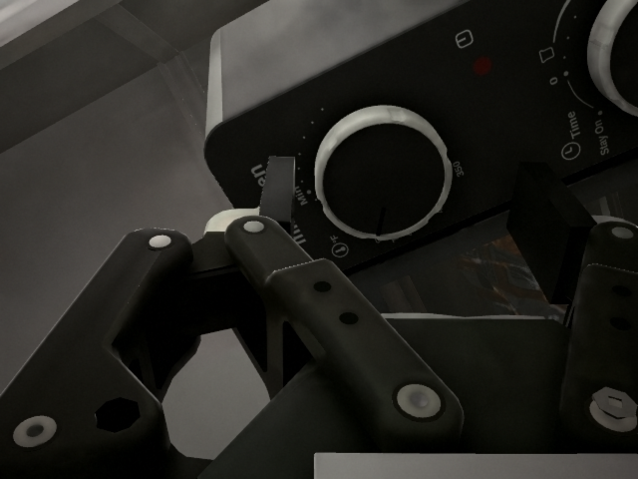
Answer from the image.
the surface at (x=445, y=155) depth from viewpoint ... 17.6 cm.
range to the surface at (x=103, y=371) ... 8.5 cm.
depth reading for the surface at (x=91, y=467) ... 7.4 cm.
